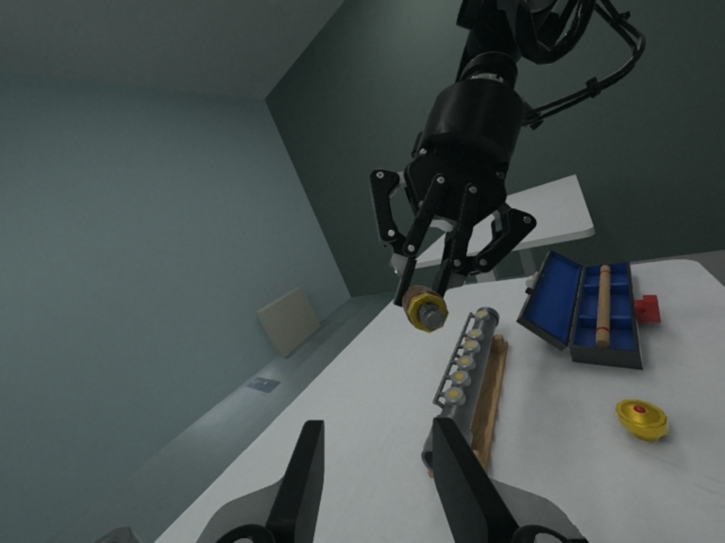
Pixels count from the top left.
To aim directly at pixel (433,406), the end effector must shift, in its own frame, down.
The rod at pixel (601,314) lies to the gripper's right.
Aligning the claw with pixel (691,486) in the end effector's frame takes 9 inches to the right and 4 inches down.
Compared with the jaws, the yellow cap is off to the right.
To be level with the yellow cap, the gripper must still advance 5 inches.
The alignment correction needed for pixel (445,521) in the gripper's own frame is 3 inches to the right and 6 inches down.
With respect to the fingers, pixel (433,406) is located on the right.
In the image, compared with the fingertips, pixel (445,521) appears lower.
